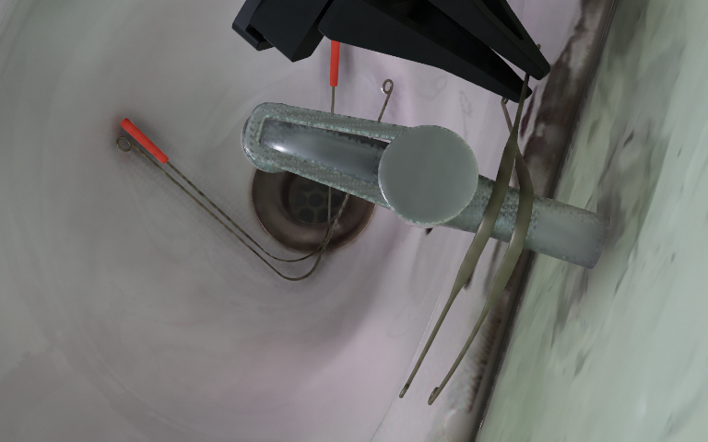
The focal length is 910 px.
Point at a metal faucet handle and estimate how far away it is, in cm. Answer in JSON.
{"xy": [421, 165], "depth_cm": 21.7}
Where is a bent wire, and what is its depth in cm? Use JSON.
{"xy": [203, 206], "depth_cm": 51.8}
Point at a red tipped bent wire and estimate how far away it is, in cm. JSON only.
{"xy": [153, 151], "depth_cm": 50.8}
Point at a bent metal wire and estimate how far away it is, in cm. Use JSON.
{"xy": [501, 184], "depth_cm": 26.1}
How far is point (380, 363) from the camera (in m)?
0.422
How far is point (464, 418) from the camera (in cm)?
37.5
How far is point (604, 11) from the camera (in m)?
0.394
